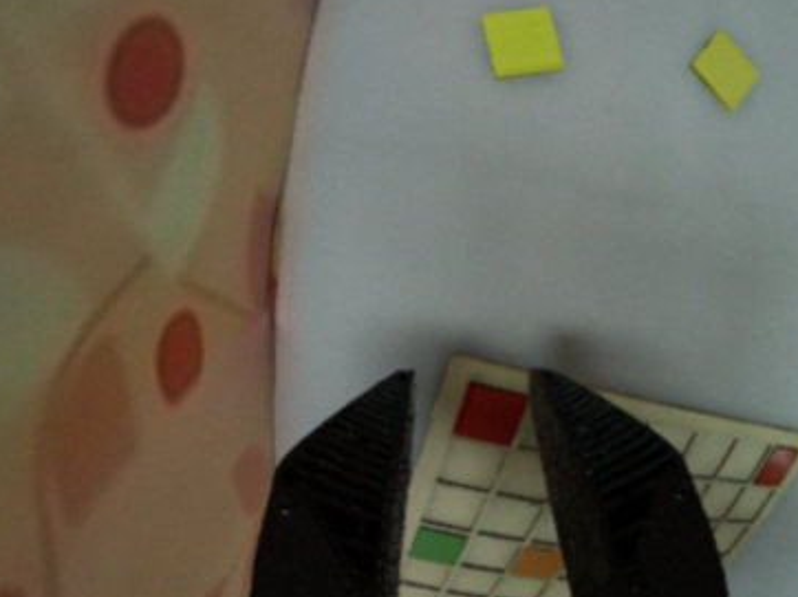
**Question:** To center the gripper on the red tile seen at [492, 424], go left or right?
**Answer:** right

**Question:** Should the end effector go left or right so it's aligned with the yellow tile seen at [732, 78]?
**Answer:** right

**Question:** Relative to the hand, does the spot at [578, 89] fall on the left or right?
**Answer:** right

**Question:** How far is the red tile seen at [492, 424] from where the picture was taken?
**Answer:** 169 mm

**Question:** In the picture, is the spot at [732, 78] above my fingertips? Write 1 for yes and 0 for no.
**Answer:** 1

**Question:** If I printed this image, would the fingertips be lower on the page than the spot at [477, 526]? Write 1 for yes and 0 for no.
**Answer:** 0

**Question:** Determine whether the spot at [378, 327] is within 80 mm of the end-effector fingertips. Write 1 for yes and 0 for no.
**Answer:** 1

